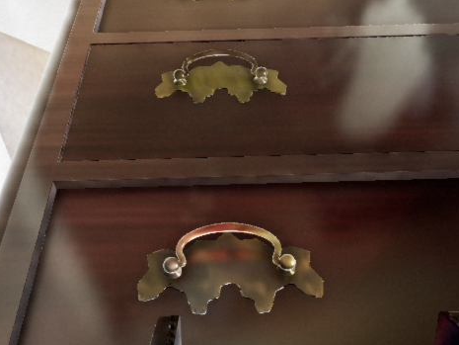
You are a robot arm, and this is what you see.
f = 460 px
Looking at the gripper, is the dresser drawer at pixel x=229, y=89 off to its left or its right?
left
How far do I need to slide sideways to line up with the point at x=305, y=9 (centimeters)?
5.4 to the right
What is the current distance between the fingertips and the point at x=436, y=0 (centimeters)? Number only.
42.2
The dresser drawer at pixel x=229, y=89 — how far ahead of the fingertips along the approach axis (centimeters)? Number only.
21.1
does the tool need to go right to center on the point at x=158, y=227
(yes/no)
no
Tell me whether the jaws would still fall short of the point at x=158, y=227 once pushed 20 centimetres along their axis. (yes/no)
no
